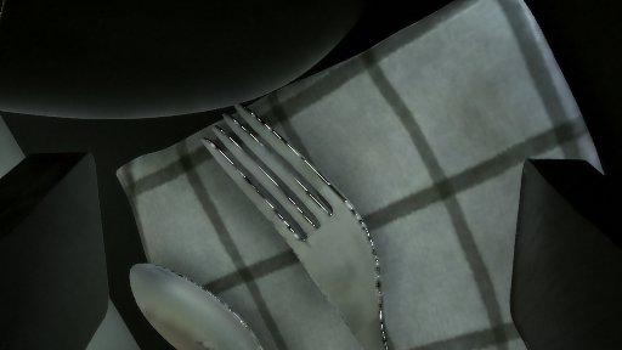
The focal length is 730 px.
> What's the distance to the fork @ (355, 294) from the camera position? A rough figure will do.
19 cm.
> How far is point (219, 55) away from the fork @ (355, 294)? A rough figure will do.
7 cm.
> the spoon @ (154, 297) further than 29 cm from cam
No.
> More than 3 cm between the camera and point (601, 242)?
Yes.
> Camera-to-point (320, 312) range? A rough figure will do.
22 cm.
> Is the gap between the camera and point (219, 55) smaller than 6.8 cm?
No.
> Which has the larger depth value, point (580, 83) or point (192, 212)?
Point (192, 212).
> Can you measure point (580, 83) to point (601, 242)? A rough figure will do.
12 cm.
